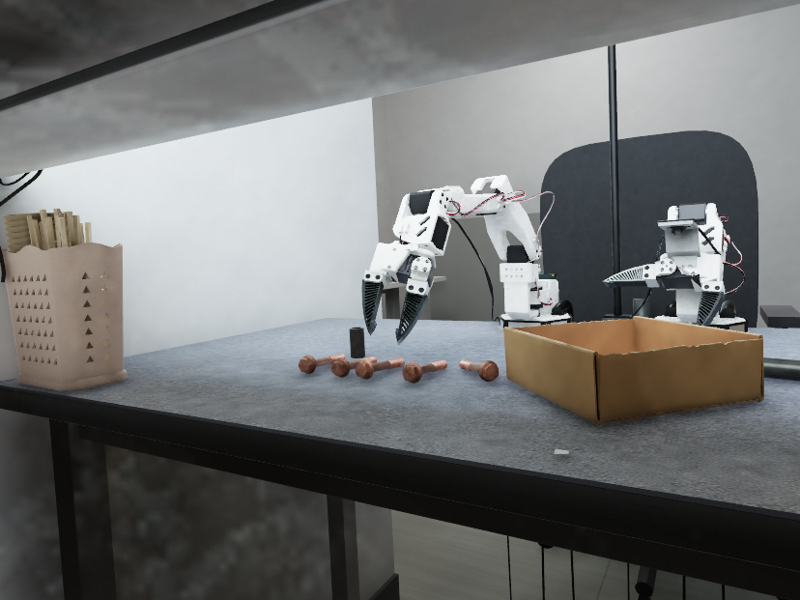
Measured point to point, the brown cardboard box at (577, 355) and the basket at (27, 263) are 55.0 centimetres apart.
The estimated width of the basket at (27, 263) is 12.4 centimetres.
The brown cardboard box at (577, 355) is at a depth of 38.2 centimetres.
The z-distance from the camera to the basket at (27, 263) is 55.4 centimetres.
